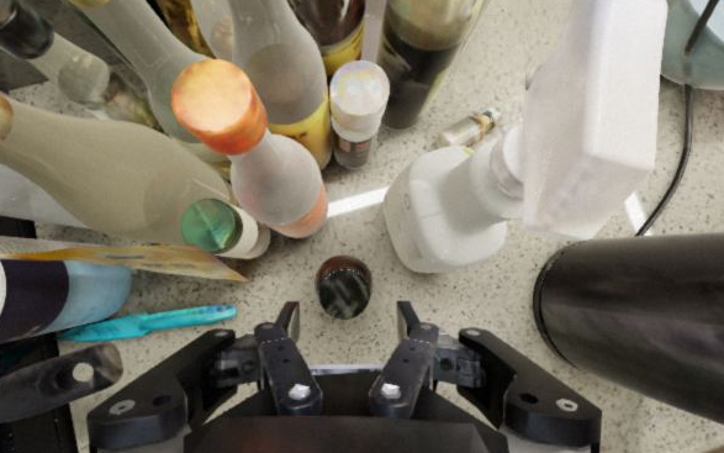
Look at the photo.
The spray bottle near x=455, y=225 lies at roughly 212 millimetres from the camera.
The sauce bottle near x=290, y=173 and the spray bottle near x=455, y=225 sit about 111 millimetres from each other.
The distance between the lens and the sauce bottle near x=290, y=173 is 198 millimetres.
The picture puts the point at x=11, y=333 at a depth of 224 millimetres.
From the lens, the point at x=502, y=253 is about 372 millimetres away.
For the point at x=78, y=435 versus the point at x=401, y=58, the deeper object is the point at x=78, y=435.
